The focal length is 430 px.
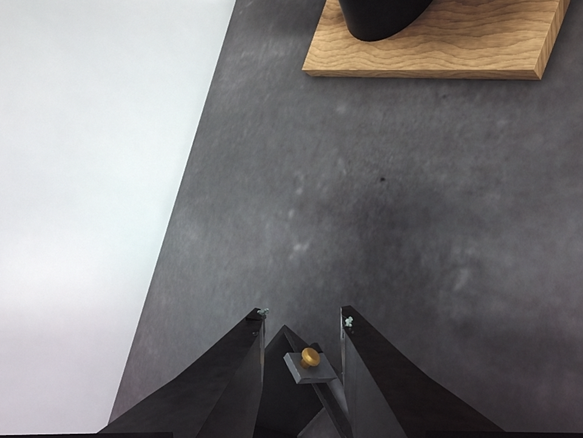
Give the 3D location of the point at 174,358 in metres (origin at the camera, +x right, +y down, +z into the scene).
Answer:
(-0.114, 0.136, 0.421)

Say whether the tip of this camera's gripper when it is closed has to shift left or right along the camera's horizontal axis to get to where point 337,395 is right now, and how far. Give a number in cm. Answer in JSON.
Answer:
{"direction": "right", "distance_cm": 2.1}

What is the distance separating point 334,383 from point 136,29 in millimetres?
429

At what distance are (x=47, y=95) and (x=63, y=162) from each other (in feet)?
0.216

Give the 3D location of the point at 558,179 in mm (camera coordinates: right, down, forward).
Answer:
(133, -20, 209)

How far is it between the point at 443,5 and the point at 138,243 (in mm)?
406

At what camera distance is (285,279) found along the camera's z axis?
0.335 meters

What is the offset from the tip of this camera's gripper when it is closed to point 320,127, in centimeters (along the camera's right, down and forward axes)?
(2.0, -10.5, 22.5)

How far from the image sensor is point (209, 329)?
0.391 meters

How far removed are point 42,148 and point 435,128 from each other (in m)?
0.379

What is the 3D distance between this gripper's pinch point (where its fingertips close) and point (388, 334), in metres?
0.153

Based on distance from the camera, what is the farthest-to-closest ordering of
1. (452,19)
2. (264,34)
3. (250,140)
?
(264,34) > (250,140) > (452,19)

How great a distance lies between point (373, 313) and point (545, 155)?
132mm

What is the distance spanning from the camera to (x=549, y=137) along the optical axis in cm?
21.7

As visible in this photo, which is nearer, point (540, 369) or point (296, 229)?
point (540, 369)

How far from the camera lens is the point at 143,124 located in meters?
0.494

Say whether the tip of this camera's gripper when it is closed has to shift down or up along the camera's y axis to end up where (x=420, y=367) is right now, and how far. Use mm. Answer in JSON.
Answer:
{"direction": "down", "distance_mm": 52}

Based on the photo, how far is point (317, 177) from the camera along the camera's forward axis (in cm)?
33.5

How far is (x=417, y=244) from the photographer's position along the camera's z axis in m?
0.258

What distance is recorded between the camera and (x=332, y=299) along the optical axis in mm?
296

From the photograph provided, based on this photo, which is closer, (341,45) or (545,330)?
(545,330)

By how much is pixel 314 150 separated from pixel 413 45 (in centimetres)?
10.7

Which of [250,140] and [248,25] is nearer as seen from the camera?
[250,140]

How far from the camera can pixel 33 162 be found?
43.2cm

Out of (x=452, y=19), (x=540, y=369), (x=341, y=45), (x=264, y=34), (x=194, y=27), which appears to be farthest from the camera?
(x=194, y=27)

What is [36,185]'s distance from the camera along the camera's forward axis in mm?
437

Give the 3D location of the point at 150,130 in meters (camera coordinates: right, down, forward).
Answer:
(-0.162, -0.102, 0.501)
